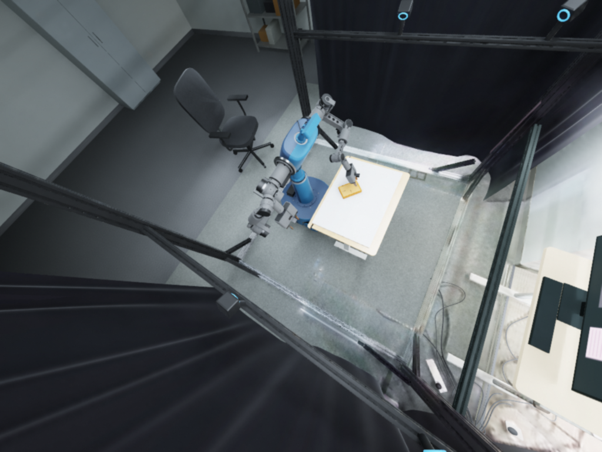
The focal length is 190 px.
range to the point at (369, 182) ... 1.7 m
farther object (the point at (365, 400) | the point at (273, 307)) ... The point at (273, 307)
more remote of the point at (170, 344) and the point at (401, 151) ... The point at (401, 151)
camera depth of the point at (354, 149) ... 2.5 m
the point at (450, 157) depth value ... 2.2 m
